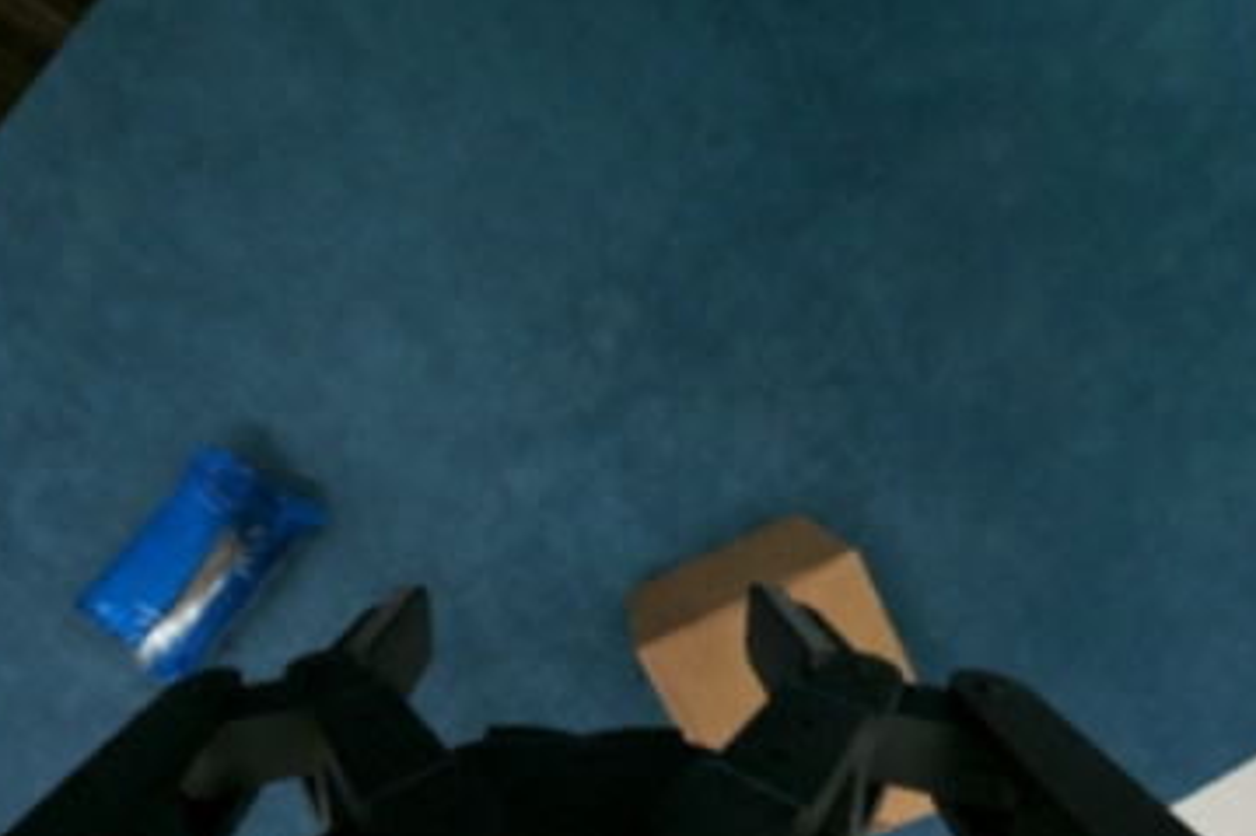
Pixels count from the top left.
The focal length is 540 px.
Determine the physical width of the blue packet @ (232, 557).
2.3 inches

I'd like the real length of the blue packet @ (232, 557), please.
3.9 inches

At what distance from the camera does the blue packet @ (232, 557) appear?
9.3 inches

